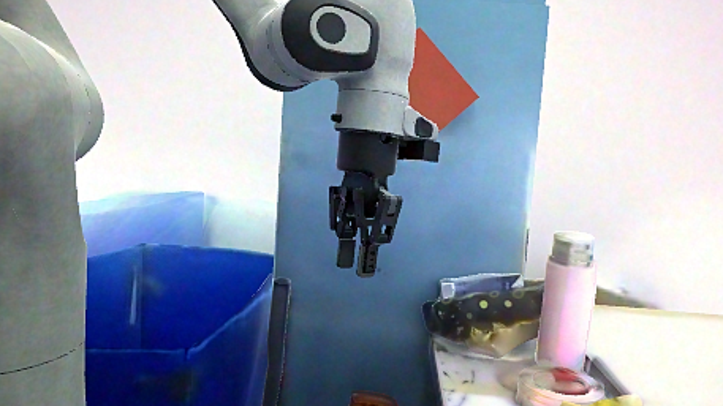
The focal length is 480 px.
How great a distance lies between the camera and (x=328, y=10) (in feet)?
1.615

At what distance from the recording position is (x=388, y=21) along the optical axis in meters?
0.540

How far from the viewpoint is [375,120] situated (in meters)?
0.547

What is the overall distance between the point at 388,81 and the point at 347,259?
231 millimetres

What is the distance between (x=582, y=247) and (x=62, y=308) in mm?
650

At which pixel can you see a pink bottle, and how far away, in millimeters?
(573,286), 712 millimeters

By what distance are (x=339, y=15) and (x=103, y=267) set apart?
1015 millimetres

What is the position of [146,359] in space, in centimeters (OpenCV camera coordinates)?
(-32.5, 23.7, 75.3)

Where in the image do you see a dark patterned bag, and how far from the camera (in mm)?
(486, 318), 763 mm

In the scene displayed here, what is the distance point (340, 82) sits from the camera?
0.567 metres

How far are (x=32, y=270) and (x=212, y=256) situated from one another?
3.492ft

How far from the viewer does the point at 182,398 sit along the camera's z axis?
769 mm

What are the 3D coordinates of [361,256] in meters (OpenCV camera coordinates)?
(0.001, 0.063, 0.570)

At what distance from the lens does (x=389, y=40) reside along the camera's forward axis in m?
0.542

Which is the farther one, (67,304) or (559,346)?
(559,346)

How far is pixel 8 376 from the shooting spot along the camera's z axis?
36.2 centimetres

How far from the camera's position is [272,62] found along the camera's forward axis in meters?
0.546

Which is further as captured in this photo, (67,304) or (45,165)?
(67,304)

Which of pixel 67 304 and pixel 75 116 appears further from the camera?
pixel 67 304
